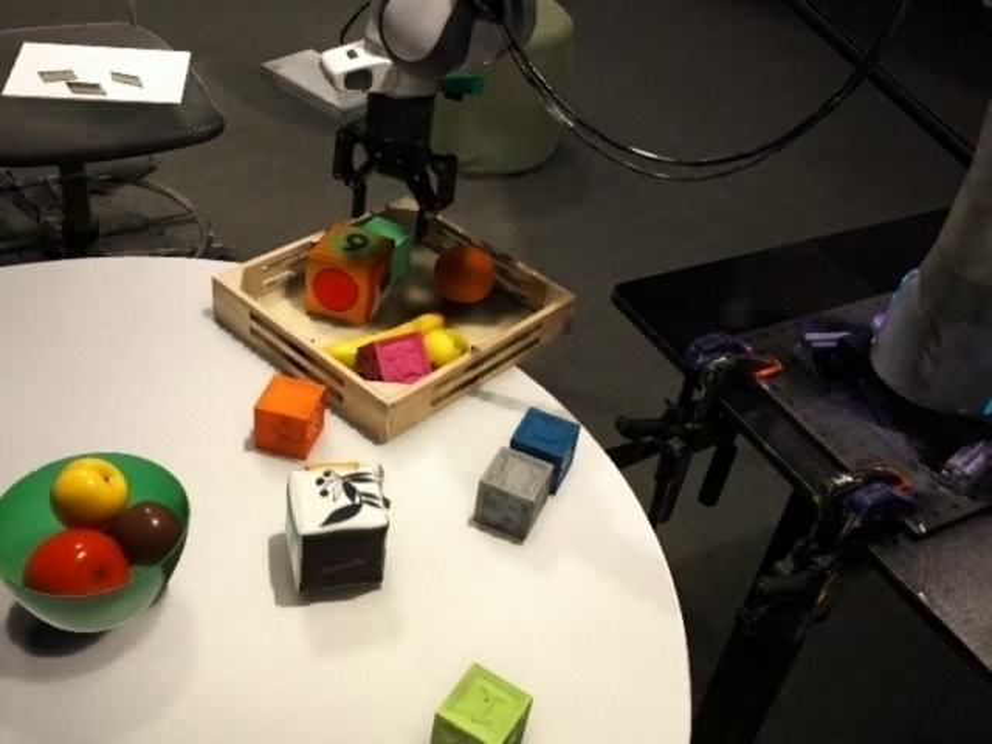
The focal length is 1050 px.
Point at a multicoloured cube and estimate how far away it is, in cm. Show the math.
Pixel: (354, 285)
Edge pixels: (335, 317), (360, 227)
Apparent span = sqrt((360 - 335)^2 + (317 - 227)^2) = 93 px
Real span ≈ 10.8 cm
Distance = focal length * real span / apparent span = 1050 * 10.8 / 93 = 121.9 cm
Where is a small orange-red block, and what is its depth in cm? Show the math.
Pixel: (289, 399)
Edge pixels: (279, 454), (297, 379)
Apparent span = sqrt((297 - 279)^2 + (454 - 379)^2) = 77 px
Real span ≈ 7.4 cm
Distance = focal length * real span / apparent span = 1050 * 7.4 / 77 = 100.9 cm
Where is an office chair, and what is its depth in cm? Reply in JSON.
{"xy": [47, 144], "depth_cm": 173.6}
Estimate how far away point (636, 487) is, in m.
2.132
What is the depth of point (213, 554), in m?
0.921
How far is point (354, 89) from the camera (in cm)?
109.5
